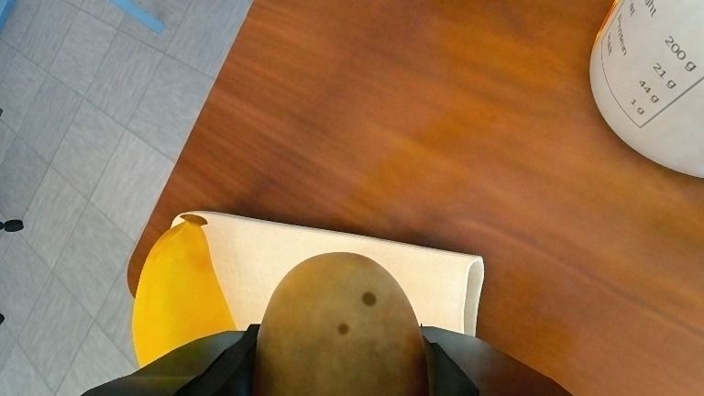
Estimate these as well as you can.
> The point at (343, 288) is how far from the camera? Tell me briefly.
Roughly 0.070 metres.
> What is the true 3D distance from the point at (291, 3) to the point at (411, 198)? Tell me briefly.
roughly 0.097 metres
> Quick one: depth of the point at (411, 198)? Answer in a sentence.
I'd estimate 0.116 metres.
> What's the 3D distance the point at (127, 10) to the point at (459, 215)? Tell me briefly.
Best guess: 1.448 metres.
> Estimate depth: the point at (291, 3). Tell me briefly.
0.145 metres, roughly.
